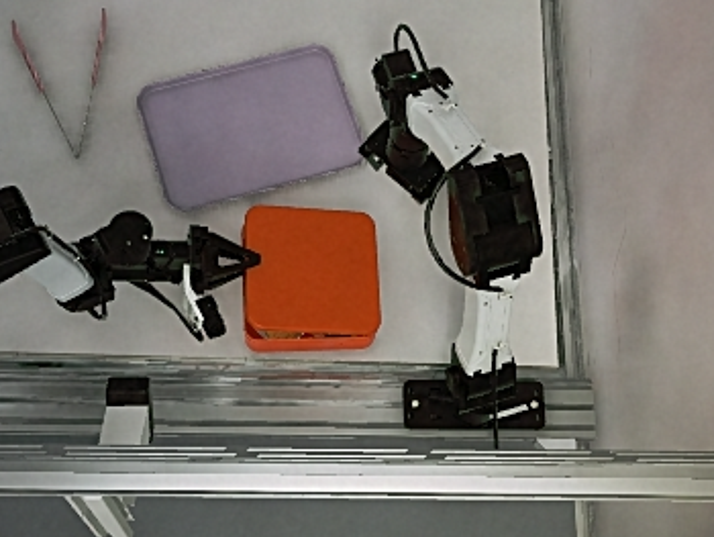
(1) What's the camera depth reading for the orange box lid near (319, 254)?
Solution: The orange box lid near (319, 254) lies at roughly 1.74 meters from the camera.
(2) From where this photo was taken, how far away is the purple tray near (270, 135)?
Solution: Along the camera's viewing axis, the purple tray near (270, 135) is 1.88 meters out.
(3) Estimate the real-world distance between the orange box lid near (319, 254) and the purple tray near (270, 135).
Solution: The distance separating the orange box lid near (319, 254) and the purple tray near (270, 135) is roughly 0.24 meters.
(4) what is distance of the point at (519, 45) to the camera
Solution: Looking through the camera, the point at (519, 45) is about 1.97 meters away.
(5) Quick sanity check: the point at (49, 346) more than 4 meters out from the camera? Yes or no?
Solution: no
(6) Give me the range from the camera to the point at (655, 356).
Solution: The estimated depth of the point at (655, 356) from the camera is 1.49 meters.
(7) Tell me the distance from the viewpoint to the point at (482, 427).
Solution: The point at (482, 427) lies at roughly 1.71 meters from the camera.
